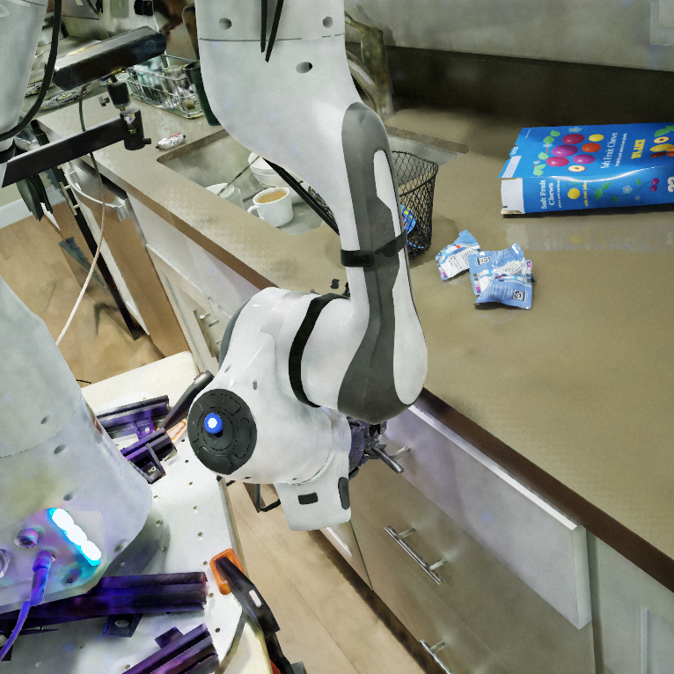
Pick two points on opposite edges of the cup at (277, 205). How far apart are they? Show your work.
Actual size ≈ 9.8 cm
Edges: (257, 194), (292, 214)
Apparent size = sqrt((292 - 257)^2 + (214 - 194)^2) = 40 px
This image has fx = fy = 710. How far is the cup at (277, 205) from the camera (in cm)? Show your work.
Depth = focal length * actual size / apparent size = 710 * 9.8 / 40 = 174.0 cm
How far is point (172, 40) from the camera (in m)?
2.407
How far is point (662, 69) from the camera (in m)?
1.065
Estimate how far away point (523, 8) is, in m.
1.234
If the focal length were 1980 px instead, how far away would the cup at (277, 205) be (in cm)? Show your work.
Depth = focal length * actual size / apparent size = 1980 * 9.8 / 40 = 485.1 cm
